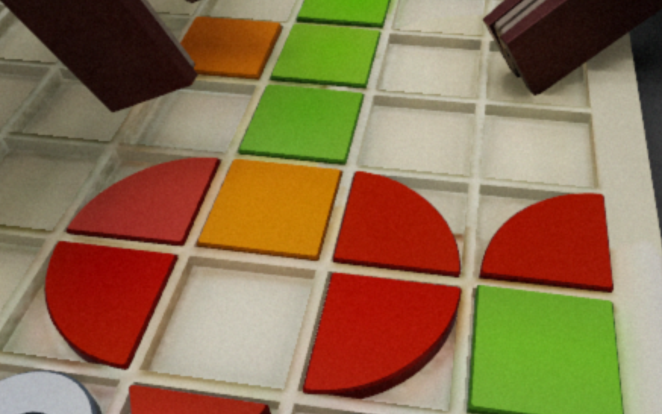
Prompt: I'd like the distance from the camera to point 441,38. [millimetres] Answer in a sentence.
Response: It's roughly 182 mm from the lens.

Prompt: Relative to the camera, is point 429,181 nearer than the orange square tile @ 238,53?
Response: Yes

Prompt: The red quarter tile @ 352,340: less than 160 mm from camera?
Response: Yes

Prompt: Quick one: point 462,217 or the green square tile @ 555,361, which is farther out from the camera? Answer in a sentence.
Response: Point 462,217 lies farther out.

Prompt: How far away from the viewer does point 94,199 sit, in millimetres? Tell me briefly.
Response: 145 mm.

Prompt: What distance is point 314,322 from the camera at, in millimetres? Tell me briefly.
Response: About 121 mm.

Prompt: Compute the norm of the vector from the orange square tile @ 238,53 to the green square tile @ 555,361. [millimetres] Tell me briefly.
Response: ~118 mm

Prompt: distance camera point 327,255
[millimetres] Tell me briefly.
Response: About 131 mm.

